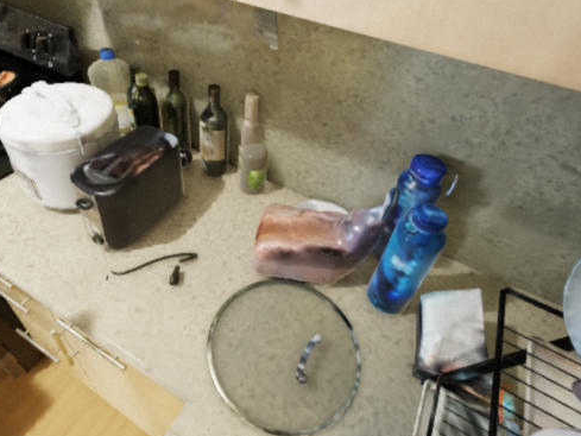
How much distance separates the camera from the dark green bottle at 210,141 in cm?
101.2 cm.
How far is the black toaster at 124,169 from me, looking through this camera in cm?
80.1 cm.
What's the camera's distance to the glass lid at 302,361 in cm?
74.8 cm.
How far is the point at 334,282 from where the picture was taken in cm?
89.8 cm.
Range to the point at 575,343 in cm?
51.7 cm.
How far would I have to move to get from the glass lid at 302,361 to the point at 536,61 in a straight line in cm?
59.8 cm.
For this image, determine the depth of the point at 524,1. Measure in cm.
38.2 cm.
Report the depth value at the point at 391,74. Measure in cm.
77.9 cm.
